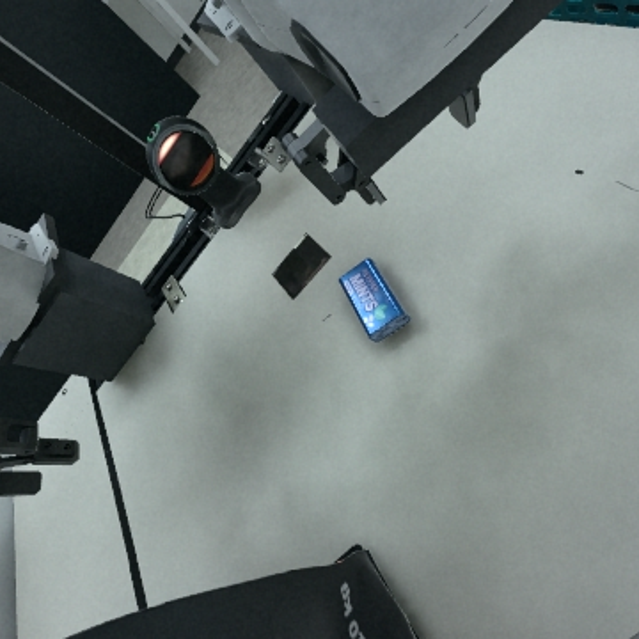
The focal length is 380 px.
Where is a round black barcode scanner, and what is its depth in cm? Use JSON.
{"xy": [169, 144], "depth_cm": 48.6}
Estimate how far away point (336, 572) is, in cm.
27.5
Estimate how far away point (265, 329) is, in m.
0.476
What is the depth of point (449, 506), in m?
0.295
